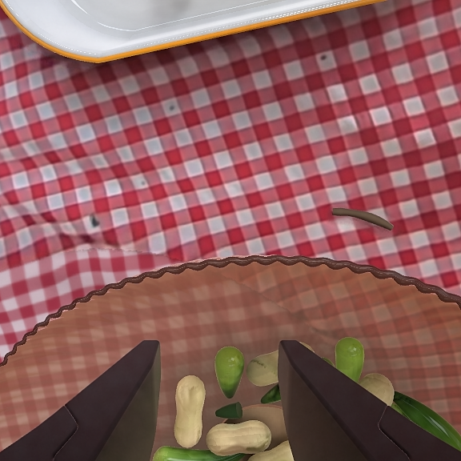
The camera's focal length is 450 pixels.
In the wrist camera view, aligning the jaws with the small twig takes a move of 71 mm to the right and 8 mm up.
Projected onto the approach axis, the distance from the fingertips to the pepper at column 233, row 357 comes to 93 mm.
Before approaching the peanut at column 231, row 437, the arm must first move 10 mm to the right and 107 mm down.
